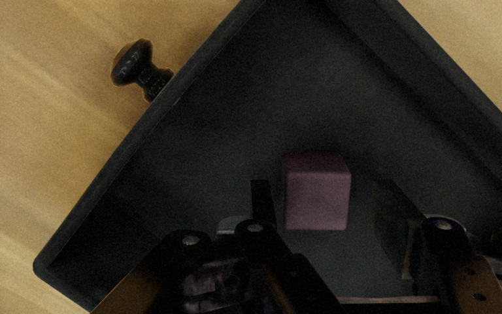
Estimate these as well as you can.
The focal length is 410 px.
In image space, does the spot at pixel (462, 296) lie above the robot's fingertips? No.
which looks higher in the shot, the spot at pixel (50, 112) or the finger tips The spot at pixel (50, 112) is higher in the shot.
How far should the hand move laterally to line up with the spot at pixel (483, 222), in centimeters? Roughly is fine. Just about 8 centimetres to the right.
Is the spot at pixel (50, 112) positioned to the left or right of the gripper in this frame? I'm going with left.
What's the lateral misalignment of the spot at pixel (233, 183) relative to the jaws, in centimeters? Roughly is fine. Approximately 4 centimetres to the left.
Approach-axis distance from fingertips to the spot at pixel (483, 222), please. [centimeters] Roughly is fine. 2 centimetres.
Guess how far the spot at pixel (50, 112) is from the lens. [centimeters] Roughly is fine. It's roughly 18 centimetres from the lens.
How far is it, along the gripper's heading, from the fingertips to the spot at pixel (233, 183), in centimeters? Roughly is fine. Looks like 2 centimetres.
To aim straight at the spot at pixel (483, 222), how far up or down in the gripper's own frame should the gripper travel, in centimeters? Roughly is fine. A correction of 2 centimetres down.
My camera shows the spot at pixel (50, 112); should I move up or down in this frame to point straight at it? In the picture, up.
